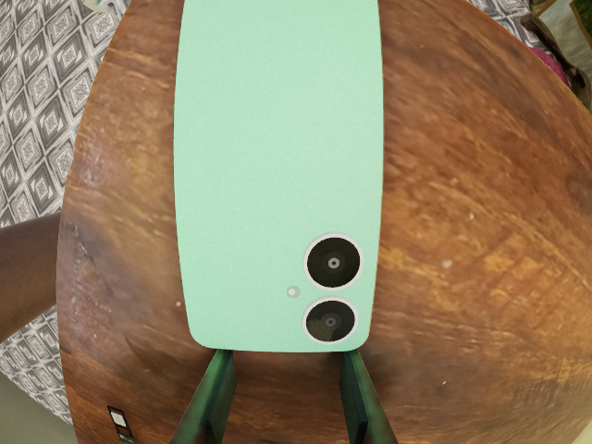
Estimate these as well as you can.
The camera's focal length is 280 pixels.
Am I, at my fingertips, closer than 900 mm to point x=3, y=276?
(1) No
(2) Yes

(2) Yes

hmm, point x=6, y=282... left of my hand or right?
(1) right
(2) left

(2) left

Moving forward 60 mm along where it's aimed, does the hand stay short of point x=7, y=293?
(1) Yes
(2) No

(1) Yes

From the fingertips, how far forward (along the gripper axis) is point x=6, y=282?
(1) 127 mm
(2) 41 mm
(3) 73 mm

(1) 127 mm

Estimate the left/right move needed to align the gripper with point x=7, y=293.
(1) 416 mm right
(2) 416 mm left

(2) 416 mm left

